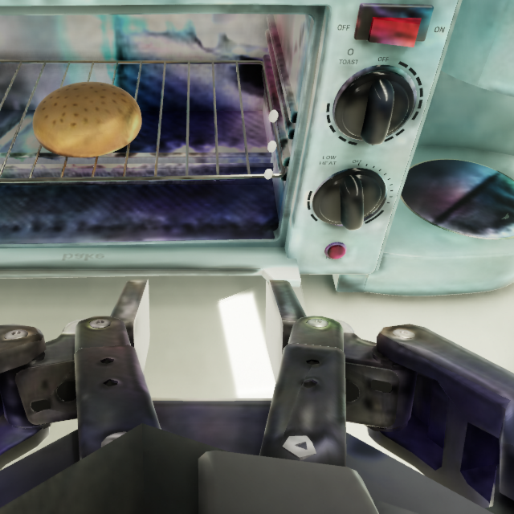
Lining up the fingers on the oven wire rack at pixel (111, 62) means moving them 0.069 metres to the left and 0.091 metres up.
Distance from the claw tips to the toy food is estimated at 0.186 metres.
If you compare the spot at pixel (443, 155) and the spot at pixel (337, 240), the one nearest the gripper jaws is the spot at pixel (337, 240).
The off-center distance of the spot at pixel (474, 65) from the gripper centerline is 0.135 metres to the right.
To aim directly at the spot at pixel (474, 65), the end effector must shift, in its own camera frame, up.
Looking down the gripper's axis, the fingertips are behind the oven wire rack by 0.275 metres.
